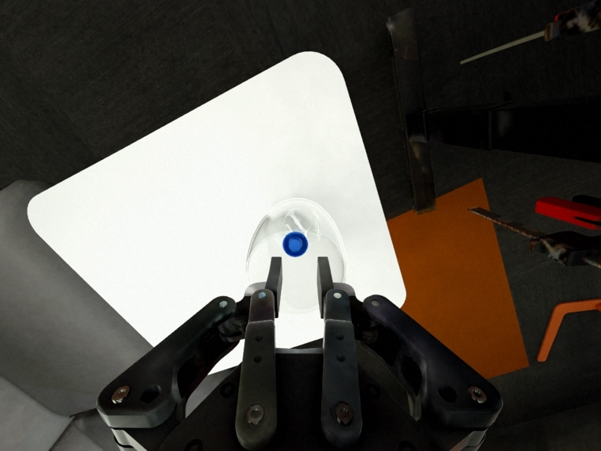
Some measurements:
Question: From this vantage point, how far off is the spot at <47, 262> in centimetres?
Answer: 53.8 cm

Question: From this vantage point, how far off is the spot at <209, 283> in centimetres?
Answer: 33.3 cm

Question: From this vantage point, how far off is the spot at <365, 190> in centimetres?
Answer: 28.0 cm

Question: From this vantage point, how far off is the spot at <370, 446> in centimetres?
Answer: 6.7 cm

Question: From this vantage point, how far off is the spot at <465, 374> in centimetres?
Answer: 8.4 cm

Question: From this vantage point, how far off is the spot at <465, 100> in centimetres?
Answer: 79.8 cm

